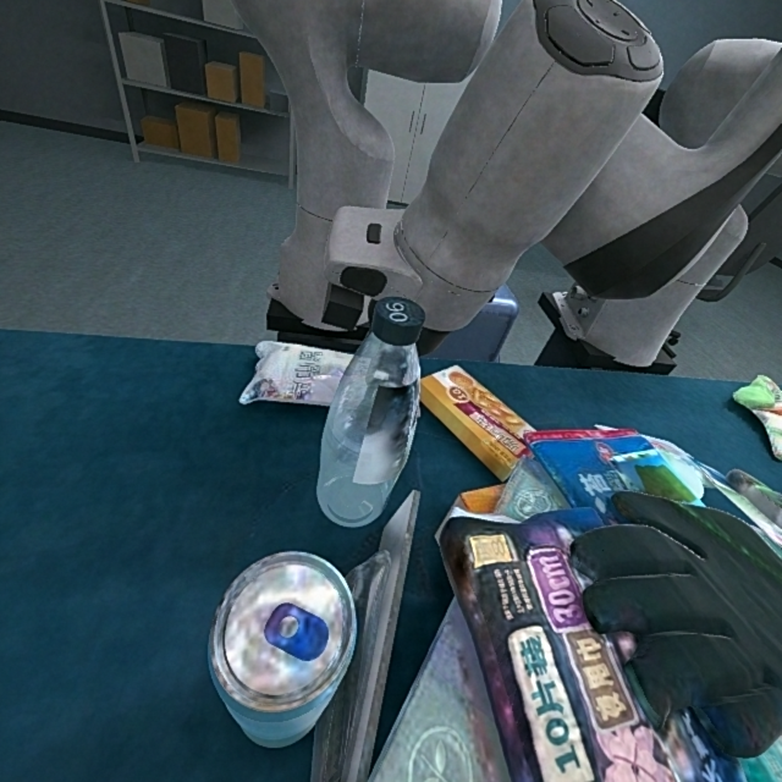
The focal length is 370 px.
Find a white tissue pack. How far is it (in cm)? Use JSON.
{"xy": [273, 381], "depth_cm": 39.0}
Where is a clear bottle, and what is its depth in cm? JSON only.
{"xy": [387, 398], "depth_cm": 22.4}
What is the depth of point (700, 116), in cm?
44.2
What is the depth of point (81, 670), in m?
0.231
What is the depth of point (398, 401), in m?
0.228
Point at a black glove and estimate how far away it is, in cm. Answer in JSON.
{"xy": [719, 599], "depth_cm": 22.5}
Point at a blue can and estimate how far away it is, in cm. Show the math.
Location: (288, 661)
Endpoints: (216, 612), (342, 679)
Apparent span = √((342 − 216)² + (679 − 612)²) = 143 px
Actual span ≈ 5.5 cm
Distance from the camera = focal length × actual span ÷ apparent span = 370 × 5.5 ÷ 143 = 14.2 cm
